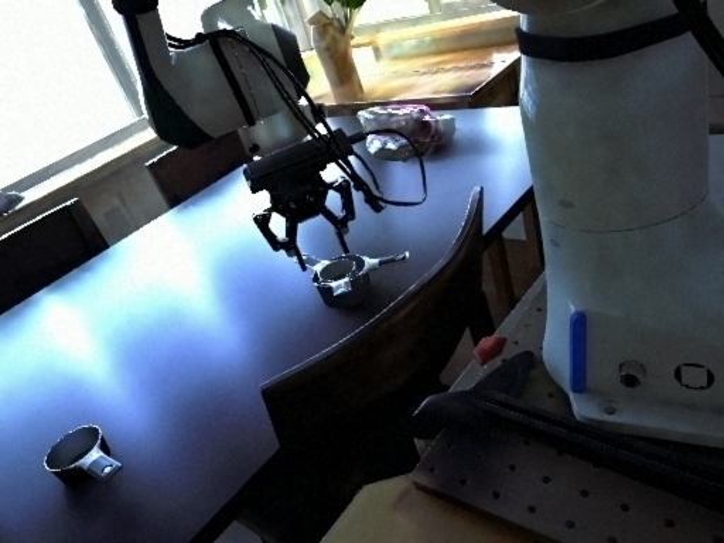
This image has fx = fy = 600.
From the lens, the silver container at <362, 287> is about 89.2 cm away.
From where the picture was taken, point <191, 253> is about 125.6 cm away.
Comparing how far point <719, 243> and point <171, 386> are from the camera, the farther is point <171, 386>.
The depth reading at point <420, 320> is 69.5 cm.
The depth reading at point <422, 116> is 127.1 cm.
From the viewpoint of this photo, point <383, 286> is 92.0 cm away.
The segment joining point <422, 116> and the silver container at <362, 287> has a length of 53.3 cm.
